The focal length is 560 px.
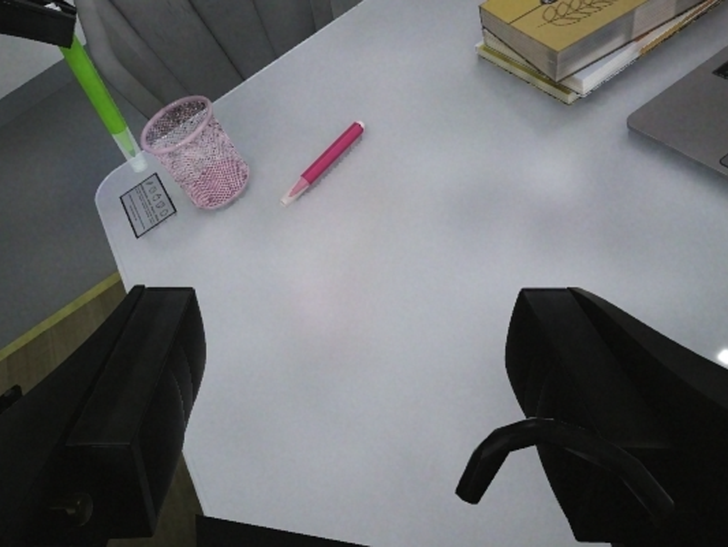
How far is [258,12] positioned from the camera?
1.12m

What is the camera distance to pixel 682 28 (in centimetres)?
55.9

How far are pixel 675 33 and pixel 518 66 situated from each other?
14.6cm

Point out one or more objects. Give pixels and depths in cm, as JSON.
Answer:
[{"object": "green marker pen", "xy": [75, 58], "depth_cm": 38.6}, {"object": "book", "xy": [627, 55], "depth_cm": 52.6}, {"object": "pink pen holder", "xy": [219, 192], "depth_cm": 64.6}, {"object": "pink marker pen", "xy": [327, 162], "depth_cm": 60.3}]

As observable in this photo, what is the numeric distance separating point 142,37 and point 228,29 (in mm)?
171

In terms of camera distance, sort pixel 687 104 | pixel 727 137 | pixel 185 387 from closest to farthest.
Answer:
pixel 185 387, pixel 727 137, pixel 687 104

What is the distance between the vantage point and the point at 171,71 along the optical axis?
1085 mm

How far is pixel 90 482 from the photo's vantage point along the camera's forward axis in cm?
7.3

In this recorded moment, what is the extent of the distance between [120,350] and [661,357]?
0.08 m

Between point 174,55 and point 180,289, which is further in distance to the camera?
point 174,55

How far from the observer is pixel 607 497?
8.0 centimetres

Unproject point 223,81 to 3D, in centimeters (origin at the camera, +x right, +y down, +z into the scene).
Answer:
(-29.2, -39.7, 114.2)

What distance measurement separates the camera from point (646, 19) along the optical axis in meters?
0.51

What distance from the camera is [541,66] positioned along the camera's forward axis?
0.53m

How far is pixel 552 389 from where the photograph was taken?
90mm

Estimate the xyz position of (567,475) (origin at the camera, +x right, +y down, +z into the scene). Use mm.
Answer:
(30, 30, 84)

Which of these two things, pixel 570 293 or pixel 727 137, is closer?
pixel 570 293

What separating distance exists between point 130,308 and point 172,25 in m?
1.14
